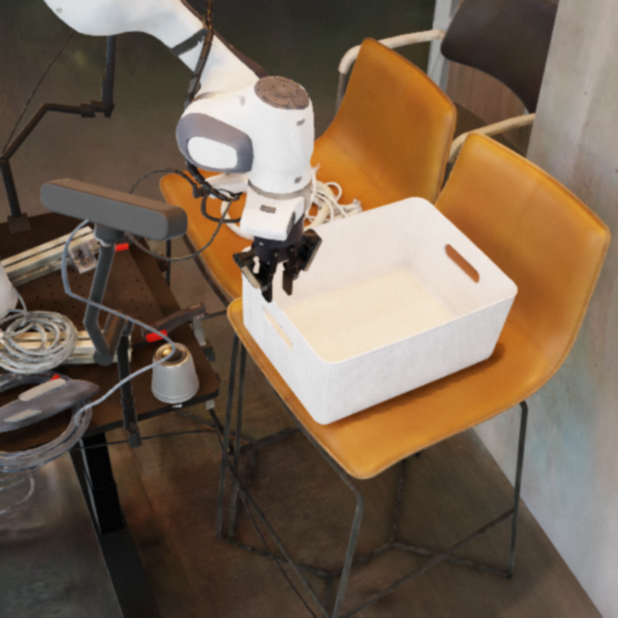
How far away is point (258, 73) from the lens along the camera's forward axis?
1.204 m

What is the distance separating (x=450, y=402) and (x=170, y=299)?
537mm

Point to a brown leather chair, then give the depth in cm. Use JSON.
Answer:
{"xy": [507, 226], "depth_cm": 155.7}

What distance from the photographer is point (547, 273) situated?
149.2 cm

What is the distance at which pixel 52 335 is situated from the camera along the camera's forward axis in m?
1.463

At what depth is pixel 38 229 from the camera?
1.763m

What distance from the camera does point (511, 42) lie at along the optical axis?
2.485 m

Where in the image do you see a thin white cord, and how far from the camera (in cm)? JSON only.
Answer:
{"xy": [316, 193], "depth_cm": 188.8}

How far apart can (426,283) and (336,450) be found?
42.6 centimetres

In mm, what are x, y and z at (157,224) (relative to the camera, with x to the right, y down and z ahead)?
(-143, -80, 840)

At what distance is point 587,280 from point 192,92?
2.278 ft

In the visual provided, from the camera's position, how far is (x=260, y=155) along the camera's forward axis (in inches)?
44.63

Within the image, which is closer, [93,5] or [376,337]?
[93,5]

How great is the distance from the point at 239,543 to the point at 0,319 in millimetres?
883

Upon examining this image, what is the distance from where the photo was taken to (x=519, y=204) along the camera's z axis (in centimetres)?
152.3

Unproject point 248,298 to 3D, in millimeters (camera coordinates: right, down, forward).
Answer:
(-101, -17, 1486)

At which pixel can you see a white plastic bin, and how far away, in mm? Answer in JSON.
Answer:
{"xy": [325, 341], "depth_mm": 1547}

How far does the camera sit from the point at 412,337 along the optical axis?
1355mm

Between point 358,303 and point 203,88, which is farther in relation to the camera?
point 358,303

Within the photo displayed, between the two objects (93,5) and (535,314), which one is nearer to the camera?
(93,5)
